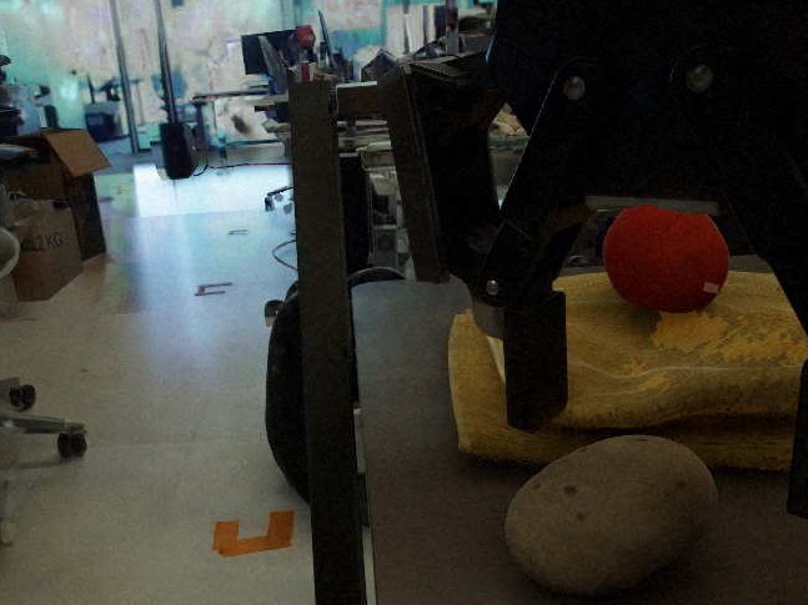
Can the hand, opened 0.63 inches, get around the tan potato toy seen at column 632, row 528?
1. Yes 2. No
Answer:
2
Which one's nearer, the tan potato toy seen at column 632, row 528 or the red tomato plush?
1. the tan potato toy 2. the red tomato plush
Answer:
1
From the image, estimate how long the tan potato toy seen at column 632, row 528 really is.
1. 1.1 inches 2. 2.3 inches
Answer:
2
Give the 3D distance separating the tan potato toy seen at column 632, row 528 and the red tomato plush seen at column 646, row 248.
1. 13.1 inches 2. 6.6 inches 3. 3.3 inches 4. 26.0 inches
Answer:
2
